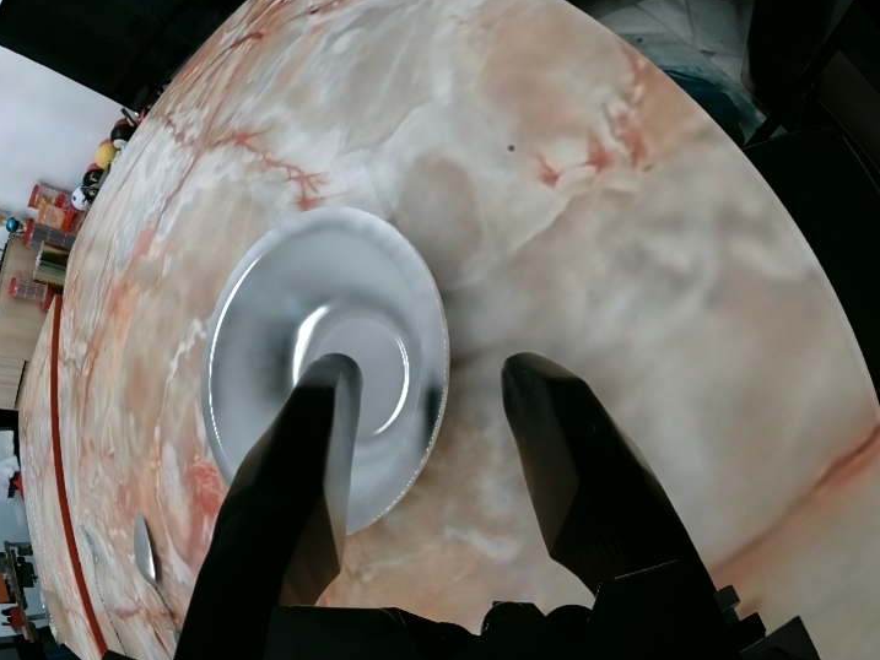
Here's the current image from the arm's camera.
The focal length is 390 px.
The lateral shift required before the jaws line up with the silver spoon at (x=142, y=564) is 24cm left.
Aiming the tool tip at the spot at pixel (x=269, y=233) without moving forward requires 6cm left and 2cm up.
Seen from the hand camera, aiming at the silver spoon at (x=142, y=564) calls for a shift down.
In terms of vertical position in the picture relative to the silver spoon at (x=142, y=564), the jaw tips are further up.
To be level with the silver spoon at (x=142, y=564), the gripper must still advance 4cm.
